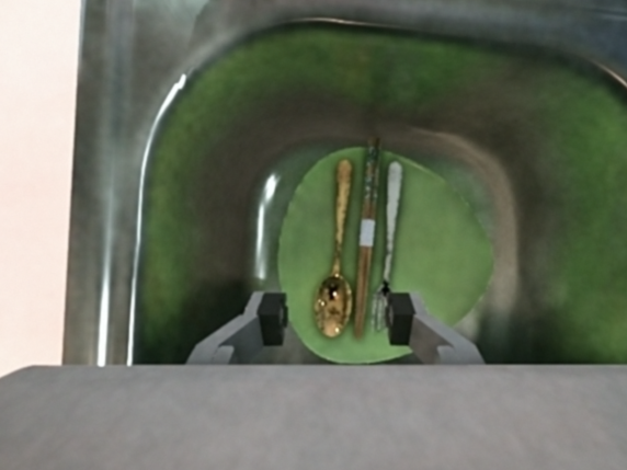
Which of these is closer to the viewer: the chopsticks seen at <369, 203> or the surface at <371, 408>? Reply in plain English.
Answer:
Of the chopsticks seen at <369, 203> and the surface at <371, 408>, the camera is closer to the surface at <371, 408>.
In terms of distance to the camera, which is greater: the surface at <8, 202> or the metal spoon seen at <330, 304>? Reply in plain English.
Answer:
When the surface at <8, 202> and the metal spoon seen at <330, 304> are compared by camera distance, the farther is the metal spoon seen at <330, 304>.
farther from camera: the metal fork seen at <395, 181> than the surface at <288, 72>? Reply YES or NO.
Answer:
YES.
